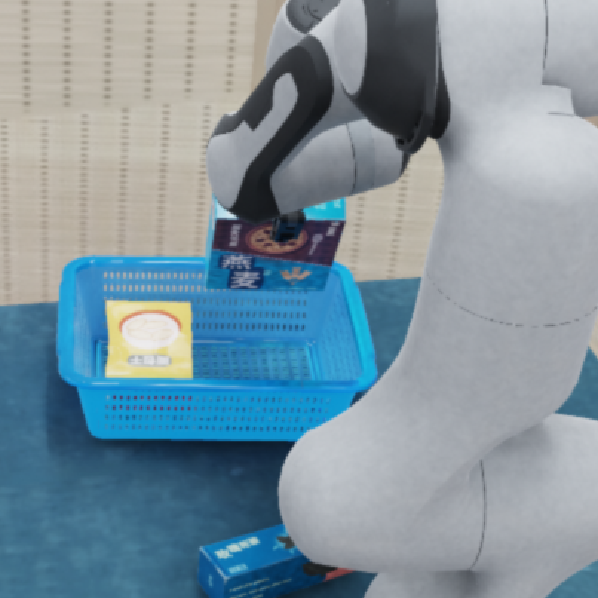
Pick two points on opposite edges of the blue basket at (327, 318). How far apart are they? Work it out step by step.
True span ≈ 35.2 cm
Edges: (56, 346), (375, 350)
Apparent span = √((375 − 56)² + (350 − 346)²) = 319 px
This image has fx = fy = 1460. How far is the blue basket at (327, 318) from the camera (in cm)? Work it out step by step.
Depth = focal length × true span ÷ apparent span = 1460 × 35.2 ÷ 319 = 161.1 cm
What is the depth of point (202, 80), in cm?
229.4
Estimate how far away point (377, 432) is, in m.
0.974
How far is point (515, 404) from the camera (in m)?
0.914
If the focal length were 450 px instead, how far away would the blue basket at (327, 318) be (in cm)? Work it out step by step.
Depth = focal length × true span ÷ apparent span = 450 × 35.2 ÷ 319 = 49.7 cm
